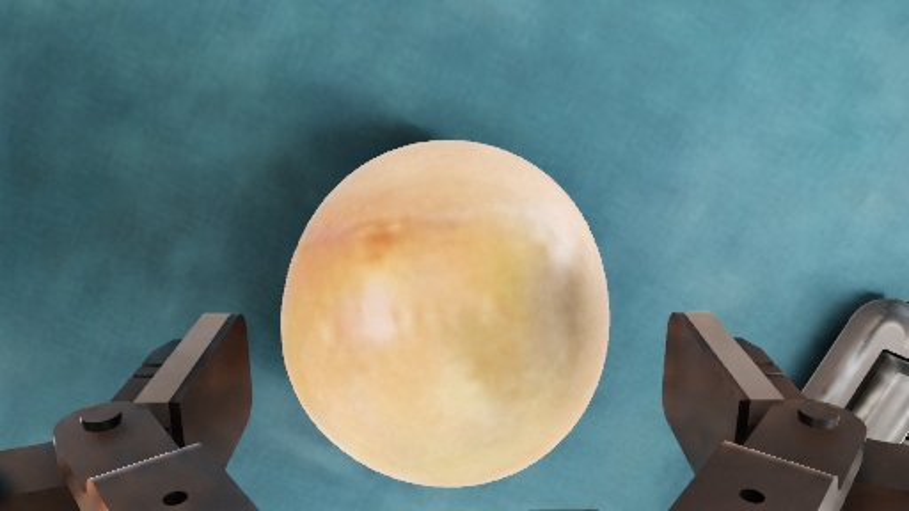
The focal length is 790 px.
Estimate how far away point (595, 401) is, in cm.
22.6
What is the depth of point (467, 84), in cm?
19.9
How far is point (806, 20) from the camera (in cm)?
19.5
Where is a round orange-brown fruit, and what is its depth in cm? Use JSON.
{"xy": [455, 263], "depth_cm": 15.0}
